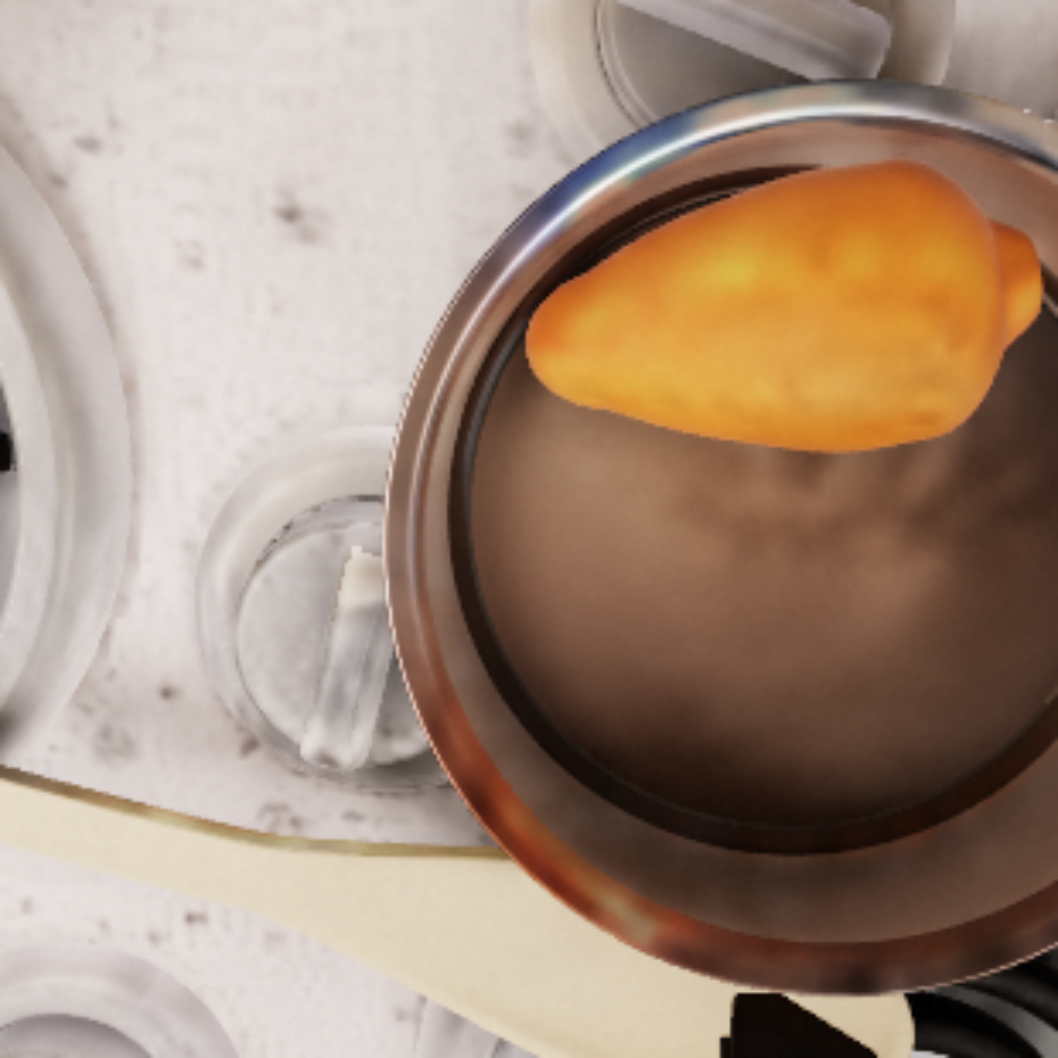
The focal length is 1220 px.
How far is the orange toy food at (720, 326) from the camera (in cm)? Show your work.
Real size ≈ 5.6 cm
Endpoints: (525, 354), (1040, 281)
Apparent size = sqrt((1040 - 525)^2 + (354 - 281)^2) = 520 px
Depth = focal length * real size / apparent size = 1220 * 5.6 / 520 = 13.1 cm
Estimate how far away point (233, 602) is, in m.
0.172
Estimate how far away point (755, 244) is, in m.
0.127
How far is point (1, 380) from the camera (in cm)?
16.1
